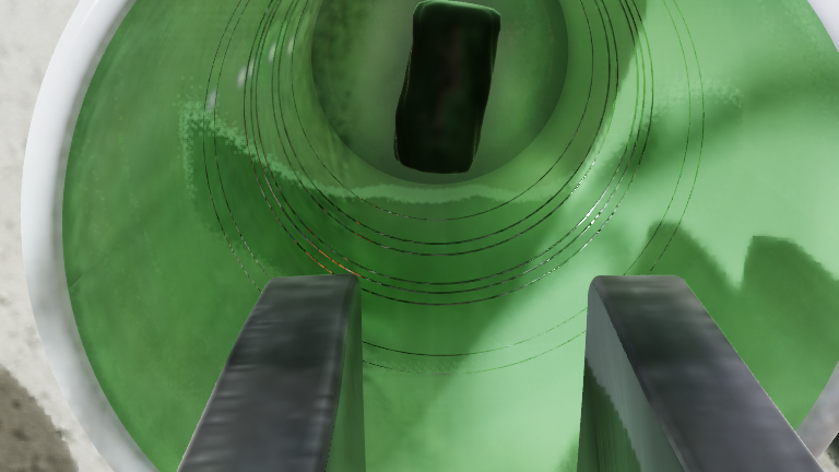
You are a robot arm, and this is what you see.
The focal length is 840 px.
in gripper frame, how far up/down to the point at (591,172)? Down: 1.5 cm
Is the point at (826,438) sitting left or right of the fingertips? Right
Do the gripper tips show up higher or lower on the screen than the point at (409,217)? Lower
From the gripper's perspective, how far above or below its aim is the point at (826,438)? Down: 1.4 cm
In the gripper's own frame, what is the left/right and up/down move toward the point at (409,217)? Left: 0.7 cm; down: 3.3 cm
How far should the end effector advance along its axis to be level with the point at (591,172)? Around 10.8 cm
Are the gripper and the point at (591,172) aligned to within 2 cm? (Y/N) N
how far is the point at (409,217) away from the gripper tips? Around 13.3 cm
